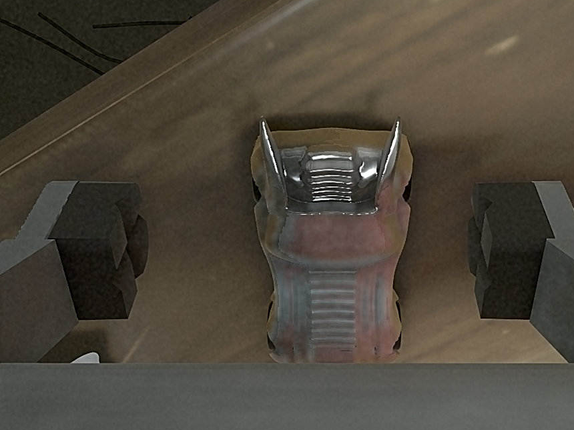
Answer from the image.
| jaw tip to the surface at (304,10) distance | 3.5 cm |
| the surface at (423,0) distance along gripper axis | 1.8 cm |
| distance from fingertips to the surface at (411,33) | 3.7 cm |
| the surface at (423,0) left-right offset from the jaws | 2.1 cm right |
